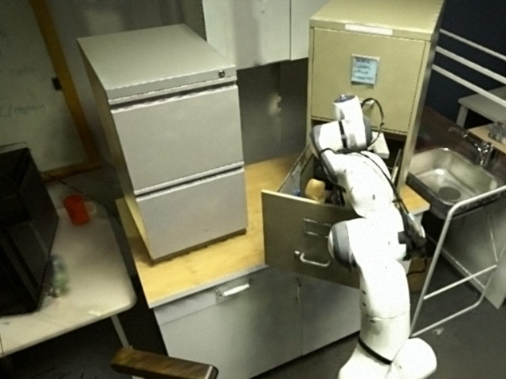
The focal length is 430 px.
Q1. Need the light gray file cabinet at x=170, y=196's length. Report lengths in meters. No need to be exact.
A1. Around 0.8 m.

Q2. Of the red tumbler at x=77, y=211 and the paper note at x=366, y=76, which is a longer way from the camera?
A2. The red tumbler.

